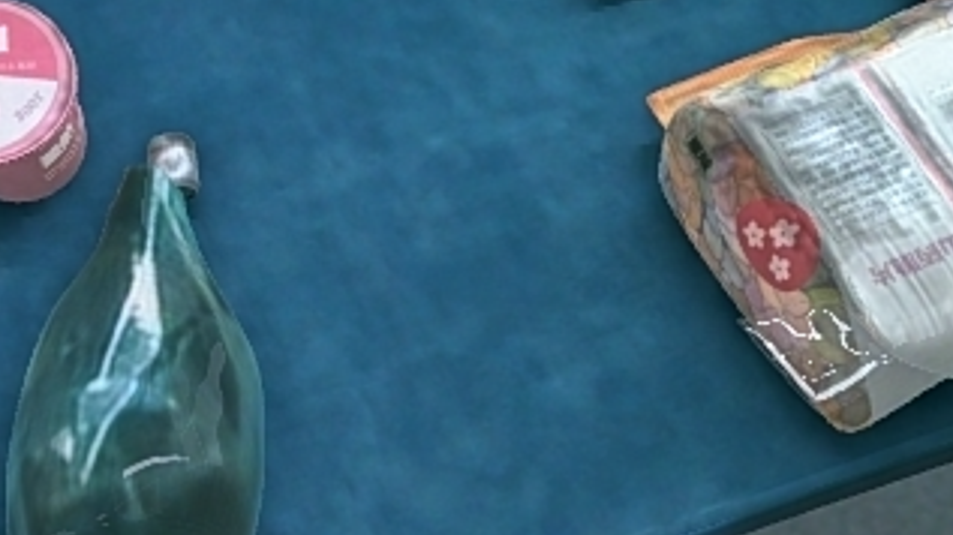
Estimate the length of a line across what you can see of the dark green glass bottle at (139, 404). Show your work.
True size ≈ 9.2 cm
Opposite edges: (18, 404), (264, 404)
Size in pixels = 264 − 18 = 246 px
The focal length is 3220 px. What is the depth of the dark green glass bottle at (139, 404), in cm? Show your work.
Depth = focal length × true size / size in pixels = 3220 × 9.2 / 246 = 120.4 cm
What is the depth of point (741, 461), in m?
1.250
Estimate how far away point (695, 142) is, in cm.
123.9
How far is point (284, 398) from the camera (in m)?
1.266
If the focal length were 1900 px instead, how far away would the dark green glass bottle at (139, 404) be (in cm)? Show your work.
Depth = focal length × true size / size in pixels = 1900 × 9.2 / 246 = 71.1 cm
